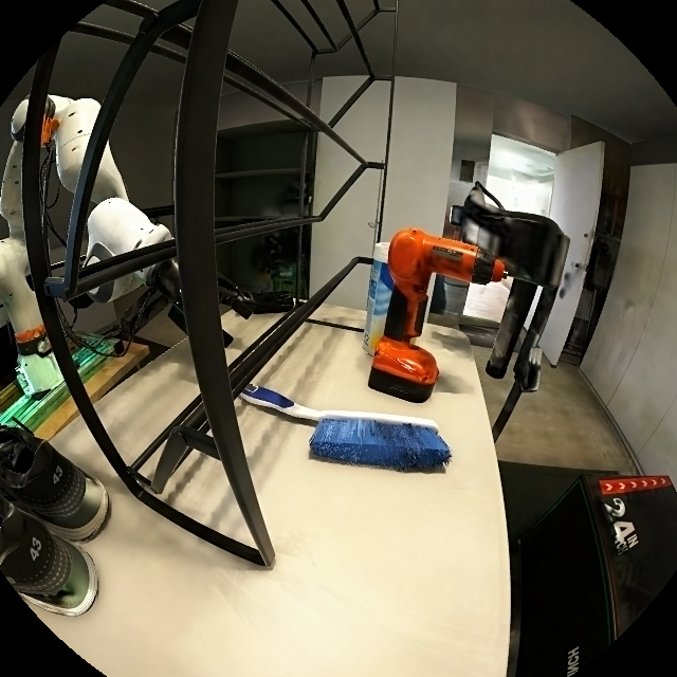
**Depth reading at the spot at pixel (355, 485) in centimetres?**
29.3 cm

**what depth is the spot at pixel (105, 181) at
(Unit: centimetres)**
32.9 cm

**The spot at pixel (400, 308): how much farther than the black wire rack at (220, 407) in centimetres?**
30.6 cm

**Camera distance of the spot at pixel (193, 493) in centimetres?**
25.2 cm

